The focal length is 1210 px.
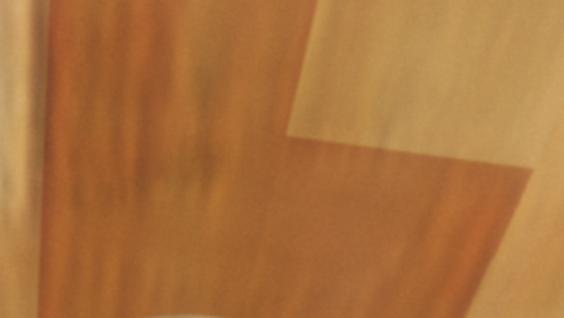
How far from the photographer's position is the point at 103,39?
133 mm

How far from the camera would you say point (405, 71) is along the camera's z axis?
0.14 meters

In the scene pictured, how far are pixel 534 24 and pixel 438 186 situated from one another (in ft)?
0.09

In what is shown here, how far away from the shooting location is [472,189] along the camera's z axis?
149mm

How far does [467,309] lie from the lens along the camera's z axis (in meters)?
0.17

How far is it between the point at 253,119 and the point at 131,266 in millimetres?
31

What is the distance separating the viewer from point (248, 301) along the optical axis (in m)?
0.16

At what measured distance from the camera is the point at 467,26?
132 mm

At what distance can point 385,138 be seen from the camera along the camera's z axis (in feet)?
0.47

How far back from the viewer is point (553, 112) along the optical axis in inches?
5.51

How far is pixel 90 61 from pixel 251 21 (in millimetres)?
19

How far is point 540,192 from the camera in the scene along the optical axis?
14.9cm

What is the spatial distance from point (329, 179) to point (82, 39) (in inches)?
1.39

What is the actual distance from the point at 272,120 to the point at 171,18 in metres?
0.02

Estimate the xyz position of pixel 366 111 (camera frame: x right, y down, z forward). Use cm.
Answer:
(1.0, -0.6, 14.0)

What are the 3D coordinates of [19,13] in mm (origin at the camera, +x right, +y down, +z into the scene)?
(-28, -16, 131)

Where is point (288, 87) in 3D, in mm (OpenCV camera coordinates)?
(1, -8, 138)

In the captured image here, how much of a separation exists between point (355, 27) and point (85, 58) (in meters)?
0.03
